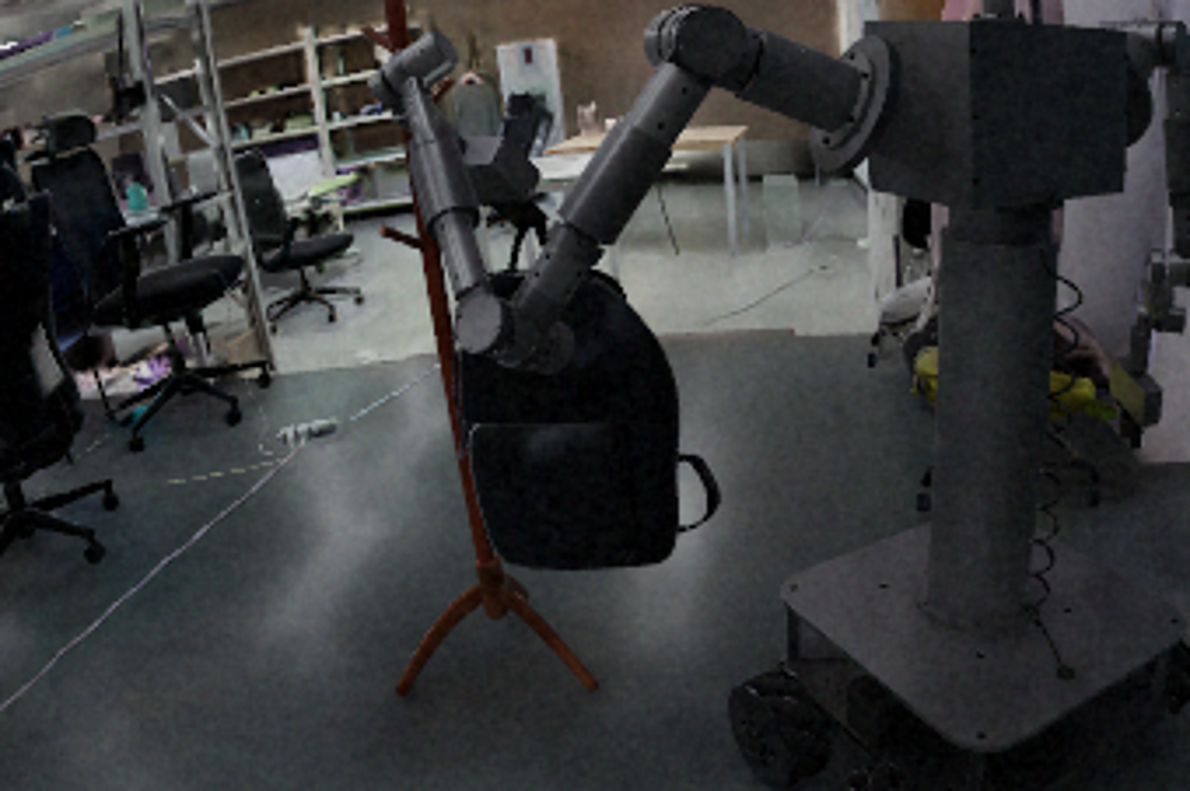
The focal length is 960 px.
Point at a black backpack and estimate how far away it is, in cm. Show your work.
Pixel: (610, 470)
Edge pixels: (472, 474), (678, 393)
Size in pixels = √((678 - 472)² + (474 - 393)²) = 221 px
Real size ≈ 31.4 cm
Depth = focal length · real size / size in pixels = 960 · 31.4 / 221 = 136.4 cm
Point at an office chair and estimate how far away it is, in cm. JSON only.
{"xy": [15, 421], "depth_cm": 212.7}
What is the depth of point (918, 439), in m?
2.58
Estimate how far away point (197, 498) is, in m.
2.69
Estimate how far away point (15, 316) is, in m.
2.08
